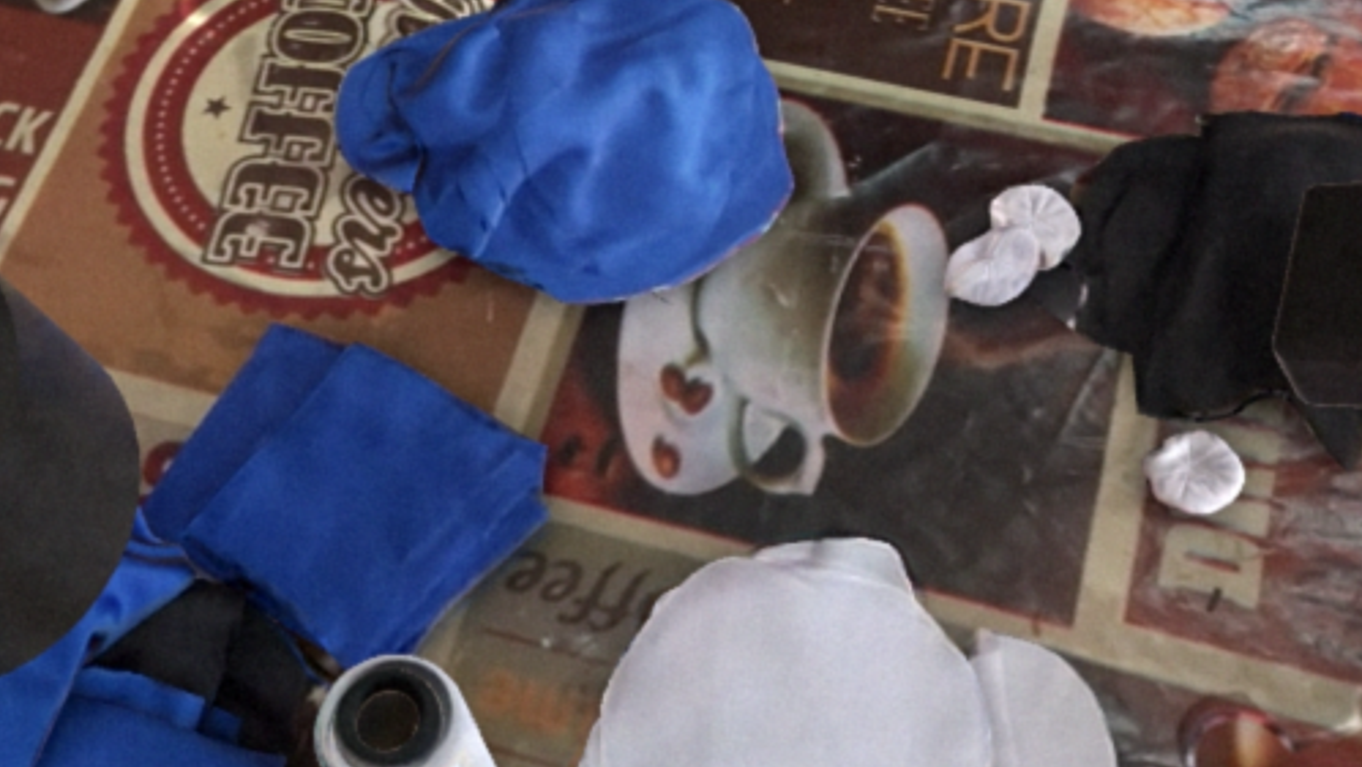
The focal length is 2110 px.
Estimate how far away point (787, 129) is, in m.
0.75
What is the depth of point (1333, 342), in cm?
40.3
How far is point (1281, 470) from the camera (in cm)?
66.2
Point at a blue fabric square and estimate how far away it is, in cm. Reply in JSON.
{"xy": [331, 541], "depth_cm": 66.6}
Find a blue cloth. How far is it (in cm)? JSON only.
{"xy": [601, 118], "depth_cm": 74.5}
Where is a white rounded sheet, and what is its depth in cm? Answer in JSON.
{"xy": [1038, 716], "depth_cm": 62.4}
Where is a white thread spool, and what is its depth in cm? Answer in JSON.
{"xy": [399, 754], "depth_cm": 52.4}
